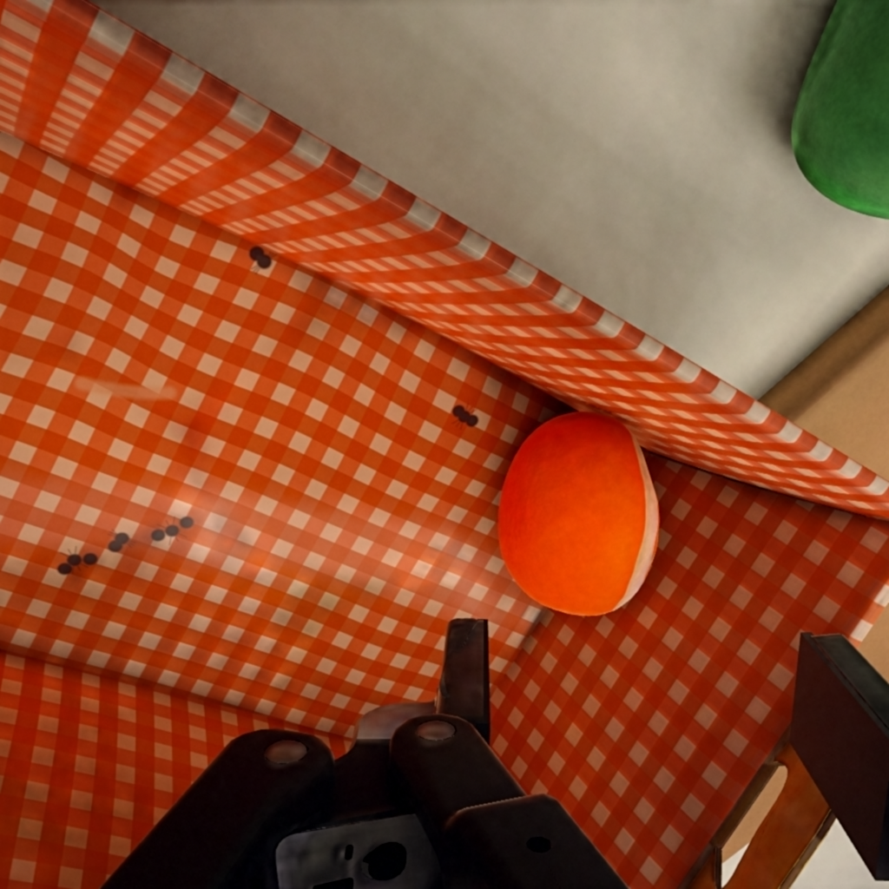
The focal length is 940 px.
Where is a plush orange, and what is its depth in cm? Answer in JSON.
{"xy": [595, 506], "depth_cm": 23.6}
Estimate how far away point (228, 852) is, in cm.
9.5
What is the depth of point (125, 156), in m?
0.187
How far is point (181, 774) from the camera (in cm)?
25.4
